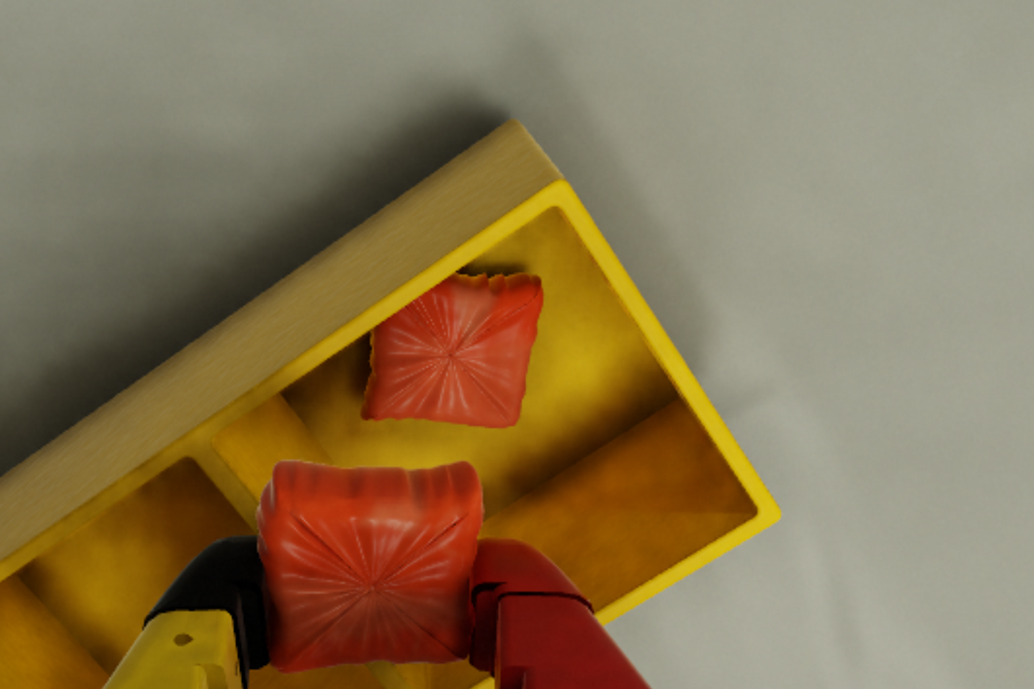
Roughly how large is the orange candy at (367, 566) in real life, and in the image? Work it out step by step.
True size: about 1.9 cm
Edge pixels: (264, 566), (470, 566)
Size in the image = 470 - 264 = 206 px
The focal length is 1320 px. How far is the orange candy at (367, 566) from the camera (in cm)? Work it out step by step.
Depth = focal length * true size / size in the image = 1320 * 1.9 / 206 = 12.2 cm
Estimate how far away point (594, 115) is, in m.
0.174
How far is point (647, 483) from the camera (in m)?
0.174
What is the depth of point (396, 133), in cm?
17.5
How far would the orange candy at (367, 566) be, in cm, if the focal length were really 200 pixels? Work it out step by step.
Depth = focal length * true size / size in the image = 200 * 1.9 / 206 = 1.8 cm
